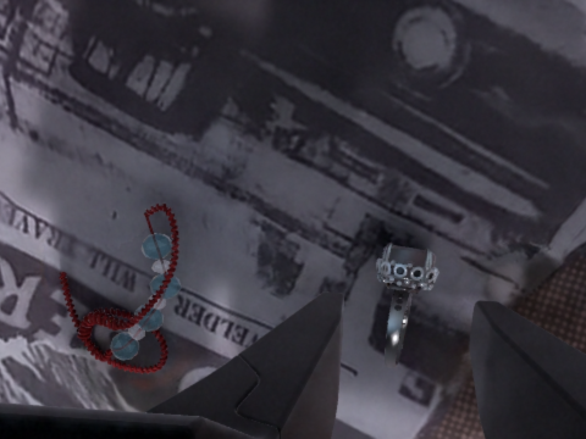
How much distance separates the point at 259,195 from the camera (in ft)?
0.476

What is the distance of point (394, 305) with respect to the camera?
13.3 centimetres

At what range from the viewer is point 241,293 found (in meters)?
0.152

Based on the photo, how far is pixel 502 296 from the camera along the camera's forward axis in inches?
5.85

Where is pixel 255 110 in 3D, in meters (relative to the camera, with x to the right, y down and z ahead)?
(-0.009, -0.026, 0.140)

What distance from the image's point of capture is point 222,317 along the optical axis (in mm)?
154

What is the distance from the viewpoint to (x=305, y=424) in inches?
2.84

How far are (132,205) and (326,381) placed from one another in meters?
0.085

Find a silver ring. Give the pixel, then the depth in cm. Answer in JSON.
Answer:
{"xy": [404, 268], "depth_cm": 13.4}

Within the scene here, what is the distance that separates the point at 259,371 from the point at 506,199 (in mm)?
90

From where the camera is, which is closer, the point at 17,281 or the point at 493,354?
the point at 493,354

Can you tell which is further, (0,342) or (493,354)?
(0,342)

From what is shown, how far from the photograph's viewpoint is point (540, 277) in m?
0.148

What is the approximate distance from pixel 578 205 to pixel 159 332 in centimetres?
11.2

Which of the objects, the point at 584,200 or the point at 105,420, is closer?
the point at 105,420

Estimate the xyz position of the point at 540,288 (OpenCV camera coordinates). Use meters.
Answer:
(0.065, 0.018, 0.148)

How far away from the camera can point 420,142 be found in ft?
0.448

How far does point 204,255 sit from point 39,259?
0.046m

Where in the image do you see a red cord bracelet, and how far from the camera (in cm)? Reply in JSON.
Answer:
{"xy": [130, 339], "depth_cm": 15.3}
